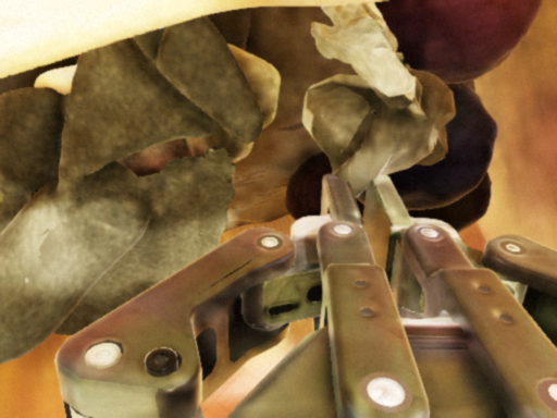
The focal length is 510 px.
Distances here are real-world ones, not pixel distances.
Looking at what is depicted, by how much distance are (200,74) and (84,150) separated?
6.4 centimetres

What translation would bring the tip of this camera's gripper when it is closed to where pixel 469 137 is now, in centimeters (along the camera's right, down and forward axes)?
(6.7, -3.2, 7.6)

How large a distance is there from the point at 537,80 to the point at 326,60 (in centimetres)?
10.2

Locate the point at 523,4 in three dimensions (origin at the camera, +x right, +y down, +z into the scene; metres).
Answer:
(0.091, -0.076, 0.190)

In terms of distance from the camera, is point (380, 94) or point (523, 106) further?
point (523, 106)

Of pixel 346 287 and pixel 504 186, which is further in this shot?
pixel 504 186

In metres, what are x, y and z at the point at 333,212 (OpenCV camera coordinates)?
(0.015, 0.001, 0.142)

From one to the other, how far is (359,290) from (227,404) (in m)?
0.349

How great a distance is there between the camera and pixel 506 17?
189 millimetres

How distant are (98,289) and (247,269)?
174mm

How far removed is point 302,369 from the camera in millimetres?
86

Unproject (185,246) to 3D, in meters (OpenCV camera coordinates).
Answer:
(-0.046, 0.019, 0.254)

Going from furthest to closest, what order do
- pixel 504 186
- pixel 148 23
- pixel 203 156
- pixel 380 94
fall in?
1. pixel 504 186
2. pixel 203 156
3. pixel 380 94
4. pixel 148 23

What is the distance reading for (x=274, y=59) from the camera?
24.8cm

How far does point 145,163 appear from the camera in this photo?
244 mm

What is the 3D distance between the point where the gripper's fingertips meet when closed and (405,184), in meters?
0.090

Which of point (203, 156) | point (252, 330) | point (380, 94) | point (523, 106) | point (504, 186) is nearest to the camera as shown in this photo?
point (252, 330)

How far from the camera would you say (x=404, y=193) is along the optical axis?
10.15 inches

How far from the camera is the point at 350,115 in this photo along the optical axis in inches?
6.48

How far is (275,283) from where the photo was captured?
0.387ft

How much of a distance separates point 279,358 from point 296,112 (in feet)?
0.772

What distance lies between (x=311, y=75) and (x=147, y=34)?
96mm

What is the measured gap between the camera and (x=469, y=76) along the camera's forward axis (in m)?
0.216

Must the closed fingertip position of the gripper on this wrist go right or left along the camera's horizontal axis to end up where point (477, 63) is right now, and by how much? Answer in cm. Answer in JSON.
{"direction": "right", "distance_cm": 5.4}

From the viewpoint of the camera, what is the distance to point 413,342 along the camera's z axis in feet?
0.297

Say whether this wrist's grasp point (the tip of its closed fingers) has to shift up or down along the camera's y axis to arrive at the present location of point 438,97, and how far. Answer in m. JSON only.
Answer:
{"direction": "up", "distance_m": 0.035}

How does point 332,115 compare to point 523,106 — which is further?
point 523,106
